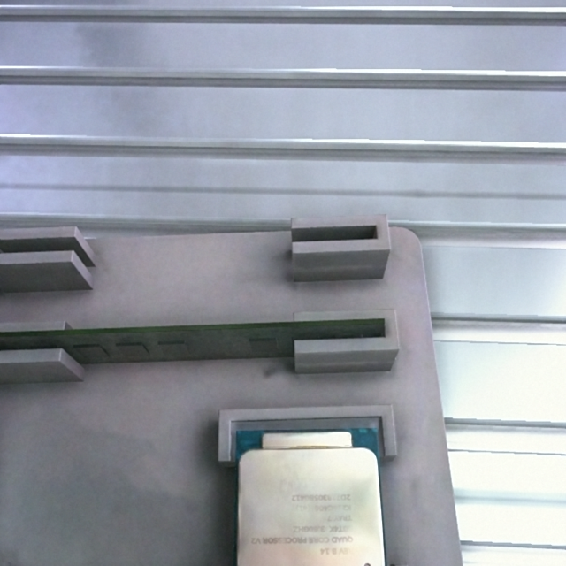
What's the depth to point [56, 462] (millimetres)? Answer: 211 millimetres from the camera.
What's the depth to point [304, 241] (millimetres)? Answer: 216 millimetres from the camera.
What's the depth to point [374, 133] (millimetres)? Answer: 274 millimetres from the camera.
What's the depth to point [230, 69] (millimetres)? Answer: 293 millimetres from the camera.
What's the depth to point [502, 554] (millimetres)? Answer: 210 millimetres from the camera.
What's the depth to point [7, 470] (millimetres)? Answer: 211 millimetres from the camera.
